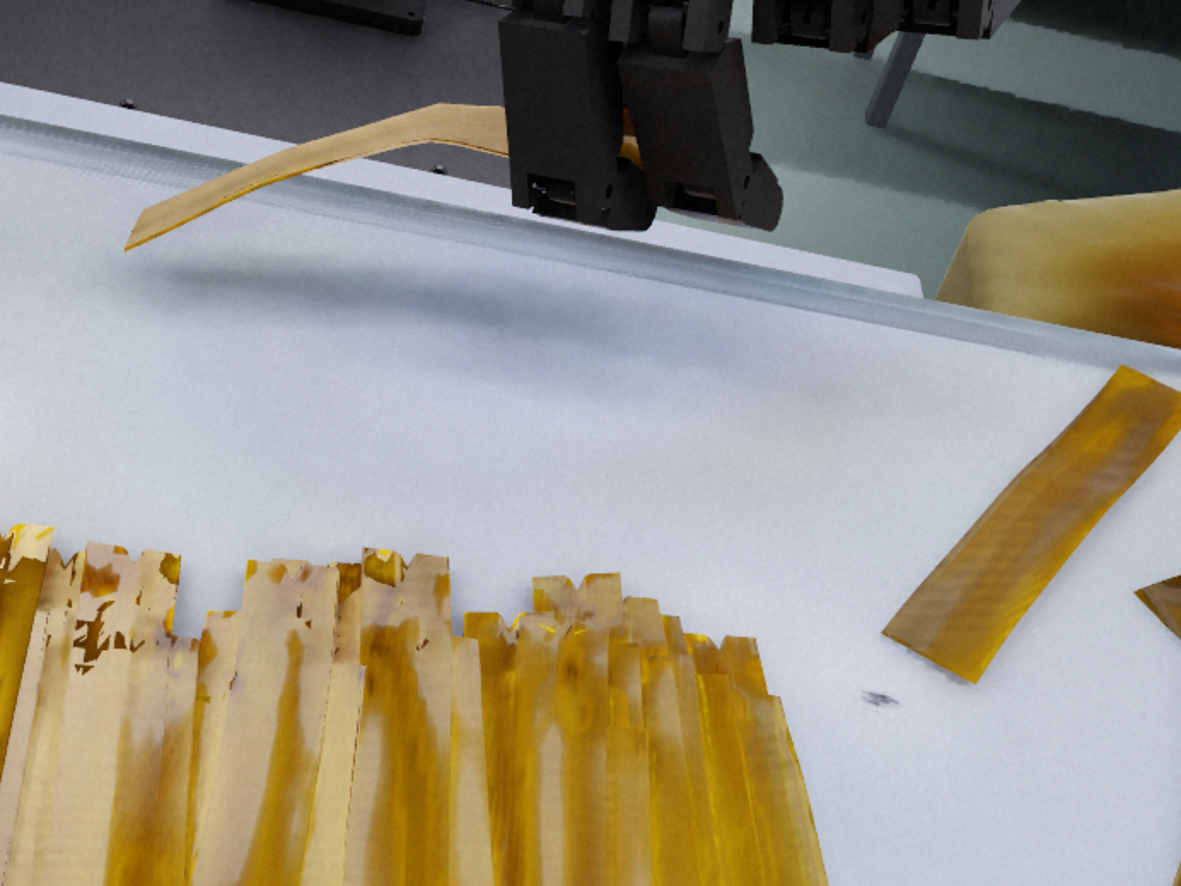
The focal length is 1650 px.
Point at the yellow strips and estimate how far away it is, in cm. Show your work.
Position in the image: (108, 827)
Opposite edges: (44, 865), (184, 880)
Apparent span = √((184 − 44)² + (880 − 865)²) = 141 px
True span ≈ 3.2 cm
Depth = focal length × true span ÷ apparent span = 1650 × 3.2 ÷ 141 = 37.4 cm
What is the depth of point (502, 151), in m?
0.468
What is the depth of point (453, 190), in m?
1.146
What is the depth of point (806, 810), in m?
0.448
